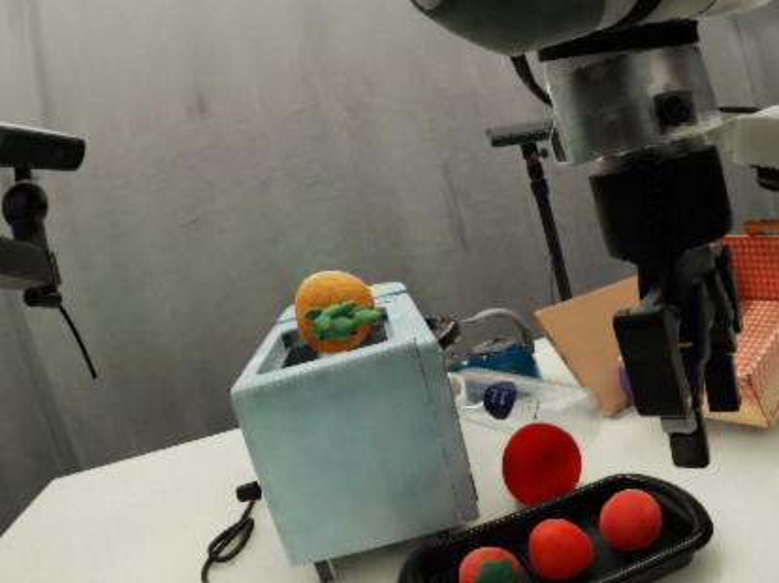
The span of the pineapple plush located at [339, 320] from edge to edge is 0.083 meters.
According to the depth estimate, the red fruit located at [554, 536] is 0.448 meters from the camera.
